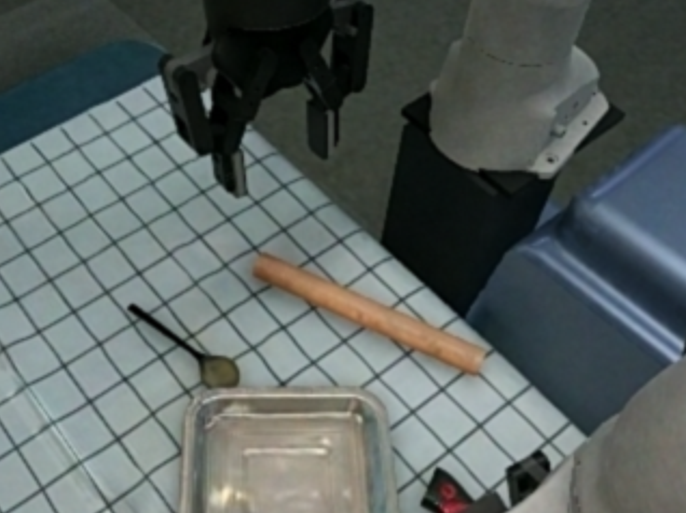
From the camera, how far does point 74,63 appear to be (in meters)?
1.00

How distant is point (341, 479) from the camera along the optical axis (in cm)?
70.8

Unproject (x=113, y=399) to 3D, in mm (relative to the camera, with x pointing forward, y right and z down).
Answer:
(736, -209, 131)

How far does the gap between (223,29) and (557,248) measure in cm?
58.5

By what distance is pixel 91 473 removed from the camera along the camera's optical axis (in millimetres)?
692

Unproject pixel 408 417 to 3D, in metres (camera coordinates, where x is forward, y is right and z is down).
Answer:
(0.752, 0.058, 0.146)

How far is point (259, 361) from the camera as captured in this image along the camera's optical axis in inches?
30.39

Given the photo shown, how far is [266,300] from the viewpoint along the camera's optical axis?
0.81 meters

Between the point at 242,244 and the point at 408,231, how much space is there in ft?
1.00

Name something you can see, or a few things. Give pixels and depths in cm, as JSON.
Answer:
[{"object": "brown wooden stick", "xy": [359, 309], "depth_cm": 79.1}, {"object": "silver metal tray", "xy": [305, 479], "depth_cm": 70.5}, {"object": "spoon", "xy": [216, 369], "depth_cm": 74.7}]

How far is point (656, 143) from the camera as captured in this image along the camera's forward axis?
0.95 m

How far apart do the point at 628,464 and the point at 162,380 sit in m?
0.52

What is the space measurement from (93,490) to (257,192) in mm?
362

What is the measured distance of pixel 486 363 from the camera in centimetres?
79.2

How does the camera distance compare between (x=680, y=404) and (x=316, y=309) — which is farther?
(x=316, y=309)

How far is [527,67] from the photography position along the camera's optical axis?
0.84 metres

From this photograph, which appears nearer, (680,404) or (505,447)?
(680,404)

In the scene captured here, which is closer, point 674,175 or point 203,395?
point 203,395
